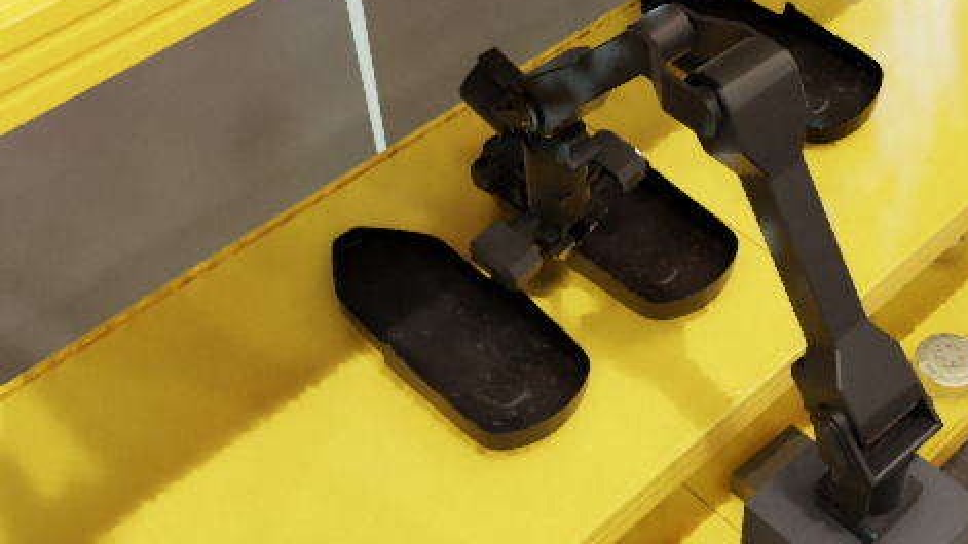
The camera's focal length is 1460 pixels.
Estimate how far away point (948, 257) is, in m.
2.196
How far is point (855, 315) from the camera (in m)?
1.086
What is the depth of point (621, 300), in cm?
141.7
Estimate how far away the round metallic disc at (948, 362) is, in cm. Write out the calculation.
Real size ~ 9.5 cm
Endpoints: (948, 333), (948, 399)
Apparent size = 399 - 333 = 66 px
Distance = focal length * real size / apparent size = 1460 * 9.5 / 66 = 210.2 cm
